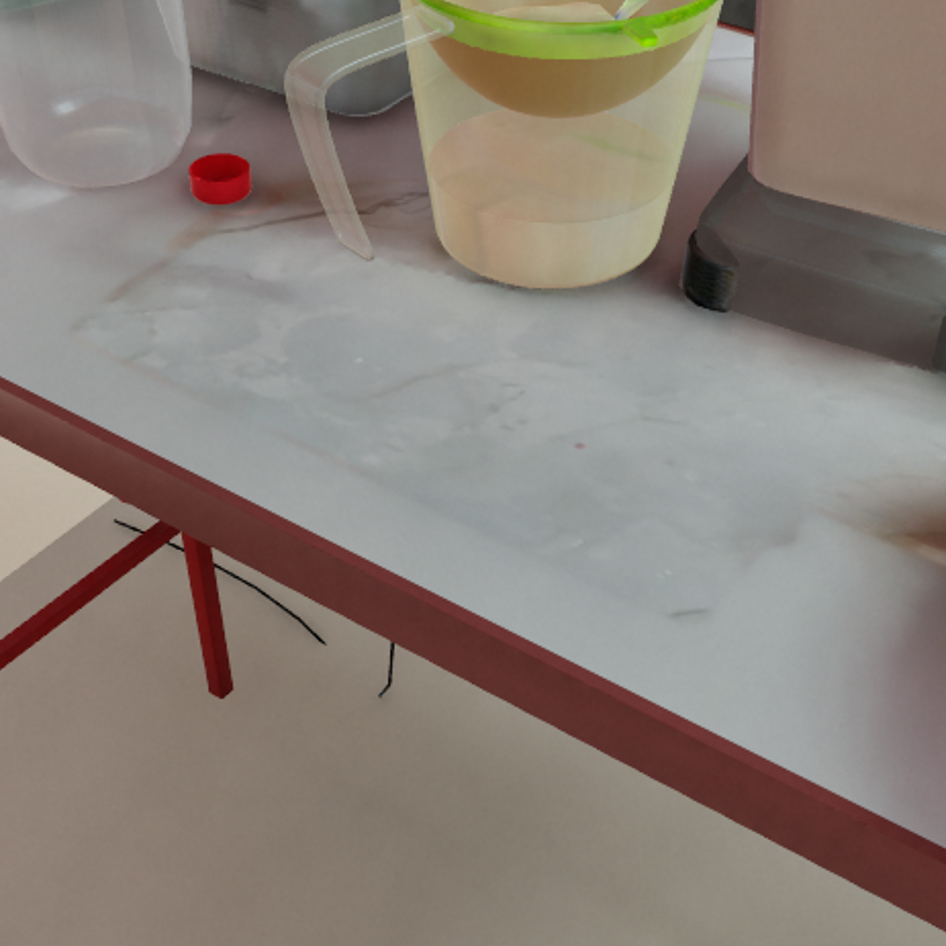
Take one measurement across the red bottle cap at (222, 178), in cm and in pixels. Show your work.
Real size ≈ 3.0 cm
Edges: (190, 178), (250, 178)
Size in the image = 250 - 190 = 60 px
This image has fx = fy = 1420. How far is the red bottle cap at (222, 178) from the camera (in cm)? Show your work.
Depth = focal length × real size / size in the image = 1420 × 3.0 / 60 = 71.0 cm
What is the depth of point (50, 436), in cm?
60.2
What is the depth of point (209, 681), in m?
1.734
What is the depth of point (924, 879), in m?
0.439
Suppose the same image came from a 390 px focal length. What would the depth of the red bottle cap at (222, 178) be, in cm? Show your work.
Depth = focal length × real size / size in the image = 390 × 3.0 / 60 = 19.5 cm
